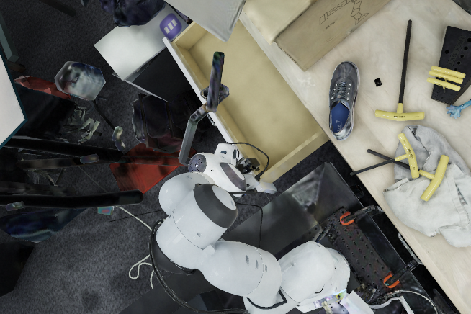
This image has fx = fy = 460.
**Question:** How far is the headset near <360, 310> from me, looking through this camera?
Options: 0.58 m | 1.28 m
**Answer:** 1.28 m

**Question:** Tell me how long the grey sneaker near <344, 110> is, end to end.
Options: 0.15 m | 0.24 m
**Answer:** 0.24 m

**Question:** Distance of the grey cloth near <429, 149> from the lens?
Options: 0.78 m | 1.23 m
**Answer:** 1.23 m

